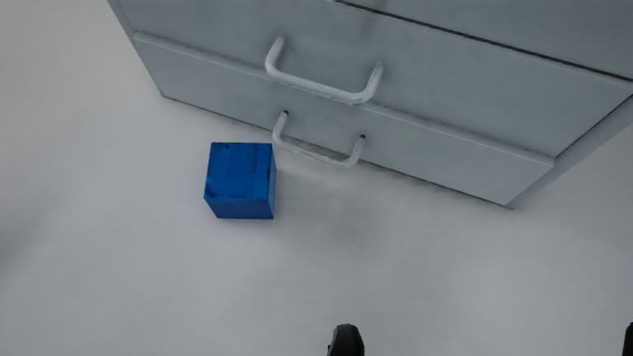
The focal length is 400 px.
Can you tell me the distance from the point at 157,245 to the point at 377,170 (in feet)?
0.650

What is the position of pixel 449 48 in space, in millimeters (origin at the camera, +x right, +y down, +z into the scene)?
(70, -68, 210)

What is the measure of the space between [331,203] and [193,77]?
0.503ft

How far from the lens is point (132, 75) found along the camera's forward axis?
40.0cm

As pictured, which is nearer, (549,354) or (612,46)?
(612,46)

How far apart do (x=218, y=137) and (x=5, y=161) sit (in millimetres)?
191

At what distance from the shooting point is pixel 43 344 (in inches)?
11.72

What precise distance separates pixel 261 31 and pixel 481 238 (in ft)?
0.782

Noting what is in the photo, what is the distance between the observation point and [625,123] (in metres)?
0.217

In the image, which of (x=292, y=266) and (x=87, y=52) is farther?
(x=87, y=52)

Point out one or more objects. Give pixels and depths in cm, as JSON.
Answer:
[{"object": "blue block", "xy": [237, 173], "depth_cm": 30.4}]

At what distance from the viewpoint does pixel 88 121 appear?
37.7 centimetres

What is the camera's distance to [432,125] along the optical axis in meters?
0.269

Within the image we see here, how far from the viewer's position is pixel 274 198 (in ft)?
1.112

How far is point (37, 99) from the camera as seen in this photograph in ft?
1.271

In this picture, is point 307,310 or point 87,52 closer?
point 307,310

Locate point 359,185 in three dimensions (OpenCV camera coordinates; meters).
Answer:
(0.038, 0.007, 0.353)

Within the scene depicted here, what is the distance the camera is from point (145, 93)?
39.1 centimetres
